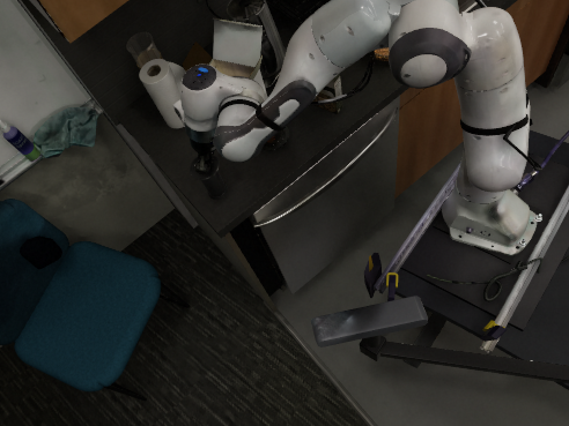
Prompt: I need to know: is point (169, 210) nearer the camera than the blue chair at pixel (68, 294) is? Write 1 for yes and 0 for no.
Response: 0

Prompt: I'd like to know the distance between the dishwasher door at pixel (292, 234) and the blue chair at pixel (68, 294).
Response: It comes to 0.89 meters.

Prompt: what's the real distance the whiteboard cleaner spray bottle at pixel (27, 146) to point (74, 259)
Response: My estimate is 0.50 meters.

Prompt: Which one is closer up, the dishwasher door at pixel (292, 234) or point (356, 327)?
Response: Going with point (356, 327).

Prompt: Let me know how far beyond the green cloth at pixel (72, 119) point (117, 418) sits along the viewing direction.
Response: Point (117, 418) sits 0.37 meters further back.

